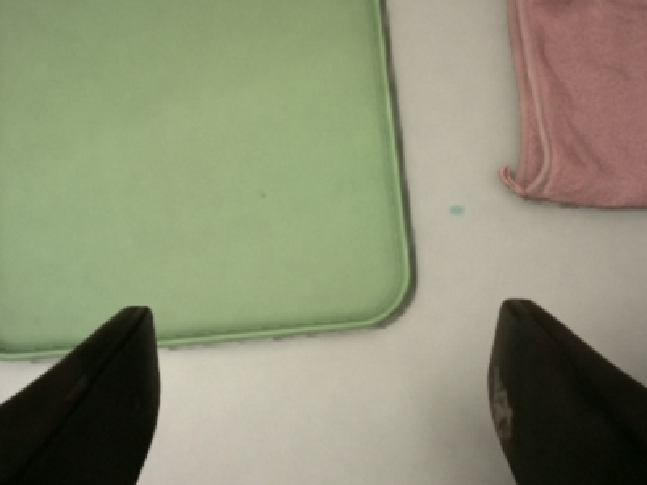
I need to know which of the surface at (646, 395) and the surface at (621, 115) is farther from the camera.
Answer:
the surface at (621, 115)
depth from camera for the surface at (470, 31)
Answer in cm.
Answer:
42.1 cm
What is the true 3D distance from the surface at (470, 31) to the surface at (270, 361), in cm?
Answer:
24.9 cm
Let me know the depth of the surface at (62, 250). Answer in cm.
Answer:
38.8 cm
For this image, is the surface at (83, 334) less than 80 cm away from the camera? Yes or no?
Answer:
yes
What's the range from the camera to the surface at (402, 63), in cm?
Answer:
41.6 cm
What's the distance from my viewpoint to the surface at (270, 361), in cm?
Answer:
38.5 cm
